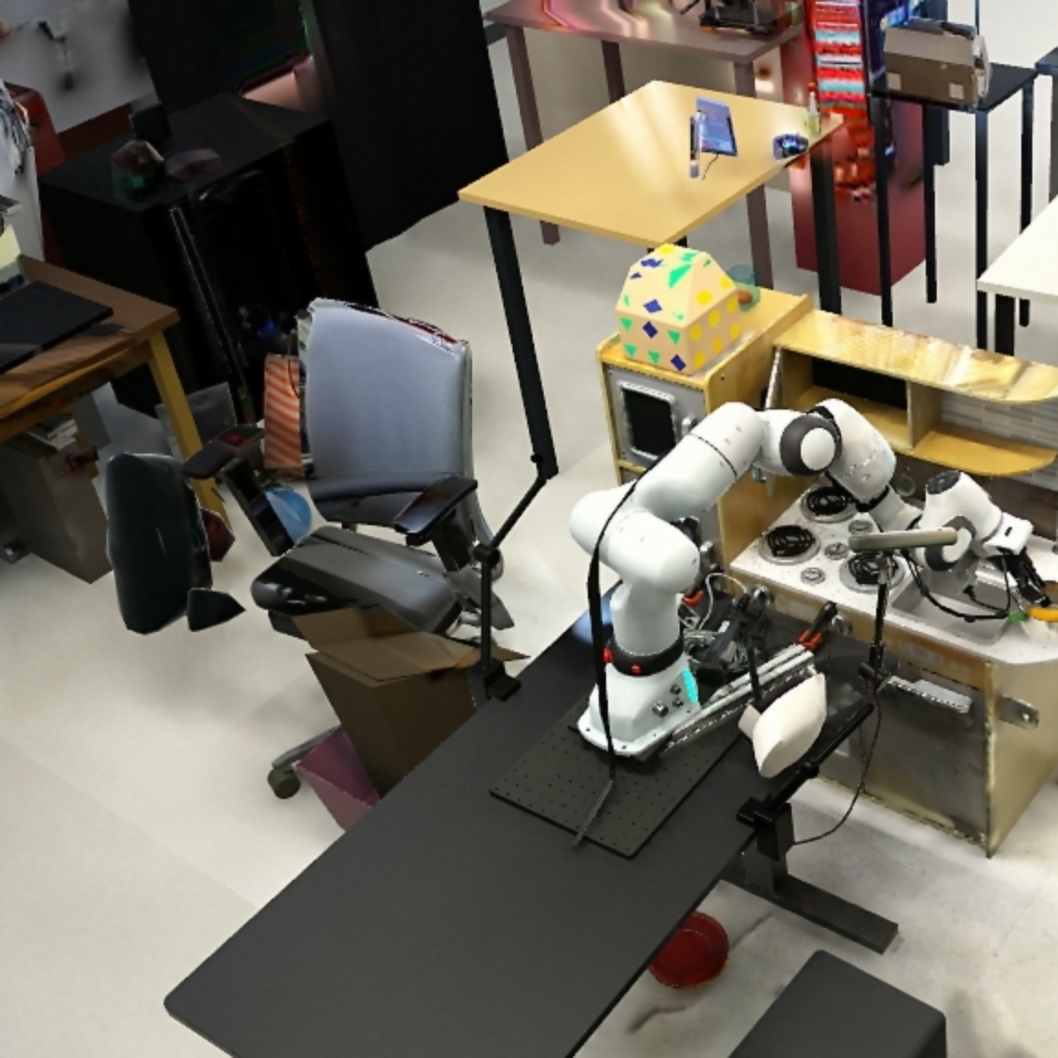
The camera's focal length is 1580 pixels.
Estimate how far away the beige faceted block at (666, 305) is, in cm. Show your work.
Physical span ≈ 25.5 cm
Endpoints: (620, 292), (741, 327)
Span in pixels = √((741 − 620)² + (327 − 292)²) = 126 px
Depth = focal length × physical span / span in pixels = 1580 × 25.5 / 126 = 319.8 cm
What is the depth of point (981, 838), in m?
3.35
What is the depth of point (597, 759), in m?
2.70
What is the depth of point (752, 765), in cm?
267.0
